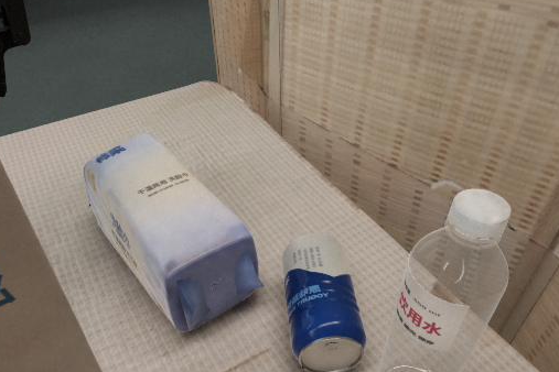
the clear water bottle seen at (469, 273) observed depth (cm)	27.4
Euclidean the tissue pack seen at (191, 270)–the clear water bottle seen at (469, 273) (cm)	21.4
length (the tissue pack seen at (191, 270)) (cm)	21.4
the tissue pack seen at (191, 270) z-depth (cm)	39.1
